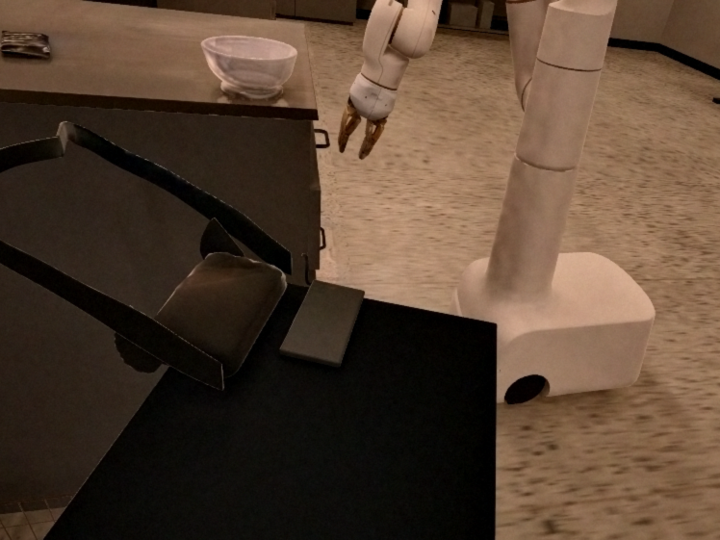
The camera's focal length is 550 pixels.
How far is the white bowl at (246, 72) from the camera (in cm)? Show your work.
True span ≈ 11.1 cm
Edge pixels: (208, 62), (291, 72)
Span in pixels = sqrt((291 - 208)^2 + (72 - 62)^2) = 84 px
Depth = focal length * true span / span in pixels = 550 * 11.1 / 84 = 72.7 cm
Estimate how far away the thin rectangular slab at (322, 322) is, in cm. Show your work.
True span ≈ 7.4 cm
Edge pixels: (297, 313), (351, 332)
Span in pixels = sqrt((351 - 297)^2 + (332 - 313)^2) = 57 px
Depth = focal length * true span / span in pixels = 550 * 7.4 / 57 = 71.4 cm
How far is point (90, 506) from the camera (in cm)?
45.7
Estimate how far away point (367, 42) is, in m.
1.045
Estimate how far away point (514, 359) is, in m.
1.400
